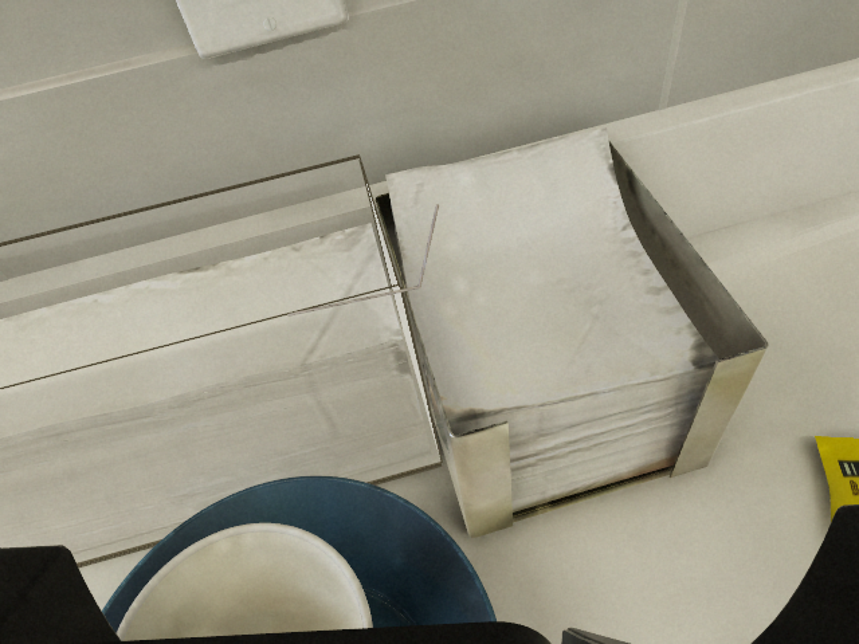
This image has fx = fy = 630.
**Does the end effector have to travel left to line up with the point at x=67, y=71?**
yep

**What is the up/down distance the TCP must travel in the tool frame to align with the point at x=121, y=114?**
11.2 cm up in the wrist view.

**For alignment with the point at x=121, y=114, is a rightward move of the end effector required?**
nope

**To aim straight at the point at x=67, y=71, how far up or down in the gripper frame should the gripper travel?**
A correction of 13.1 cm up.

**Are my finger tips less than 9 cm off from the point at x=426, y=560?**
nope

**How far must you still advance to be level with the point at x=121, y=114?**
21.3 cm along the approach axis.

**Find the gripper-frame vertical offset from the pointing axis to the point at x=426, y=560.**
The gripper should go 7.5 cm down.

